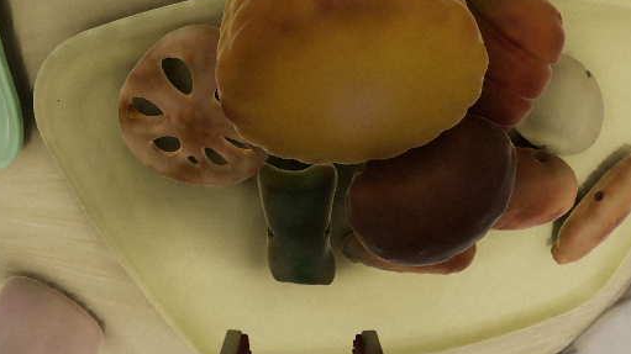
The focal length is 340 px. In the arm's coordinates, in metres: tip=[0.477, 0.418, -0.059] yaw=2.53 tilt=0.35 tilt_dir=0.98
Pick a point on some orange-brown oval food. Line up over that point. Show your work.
Orange-brown oval food: pixel (603, 205)
Where the gripper would land: (301, 266)
Error right in the image ≈ 0.134 m
Error up in the image ≈ 0.042 m
Image right, in the arm's axes = (cos(yaw), sin(yaw)) = (cos(2.53), sin(2.53)) = (-0.819, 0.574)
Image up, in the arm's axes = (-sin(yaw), cos(yaw)) = (-0.574, -0.819)
Move = error right × image right + error up × image up = 0.134 × (-0.819, 0.574) + 0.042 × (-0.574, -0.819) = (-0.134, 0.043) m
Goal = tip + move = (0.477, 0.418) + (-0.134, 0.043) = (0.343, 0.461) m
Distance to move = √((-0.134)² + 0.043²) = 0.141 m
Already lined up (within 0.02 m)? 0.141 ≥ 0.02, so no
